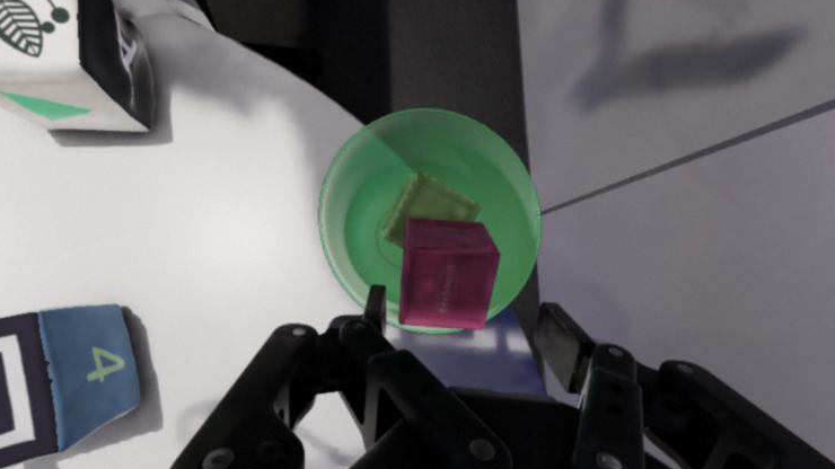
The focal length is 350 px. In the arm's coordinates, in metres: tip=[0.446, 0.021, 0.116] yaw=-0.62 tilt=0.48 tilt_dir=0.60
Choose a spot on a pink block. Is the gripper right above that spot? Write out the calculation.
Pink block: at (468, 268)
Where the gripper would land: (431, 301)
Error right in the picture ≈ 0.016 m
Error up in the picture ≈ 0.020 m
Picture right, in the arm's axes = (cos(yaw), sin(yaw)) = (cos(-0.62), sin(-0.62)) = (0.814, -0.581)
Picture up, in the arm's axes = (-sin(yaw), cos(yaw)) = (0.581, 0.814)
Move = error right · picture right + error up · picture up = 0.016 · (0.814, -0.581) + 0.020 · (0.581, 0.814) = (0.025, 0.007) m
Goal = tip + move = (0.446, 0.021) + (0.025, 0.007) = (0.471, 0.028) m
Length of the move = √(0.025² + 0.007²) = 0.026 m
Lined up (within 0.02 m)? 0.026 ≥ 0.02, so no
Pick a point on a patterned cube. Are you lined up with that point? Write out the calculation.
Patterned cube: at (9, 26)
Where the gripper would land: (431, 301)
Error right in the picture ≈ -0.256 m
Error up in the picture ≈ 0.133 m
Picture right, in the arm's axes = (cos(yaw), sin(yaw)) = (cos(-0.62), sin(-0.62)) = (0.814, -0.581)
Picture up, in the arm's axes = (-sin(yaw), cos(yaw)) = (0.581, 0.814)
Move = error right · picture right + error up · picture up = -0.256 · (0.814, -0.581) + 0.133 · (0.581, 0.814) = (-0.131, 0.257) m
Goal = tip + move = (0.446, 0.021) + (-0.131, 0.257) = (0.315, 0.278) m
Length of the move = √((-0.131)² + 0.257²) = 0.288 m
Lined up (within 0.02 m)? 0.288 ≥ 0.02, so no
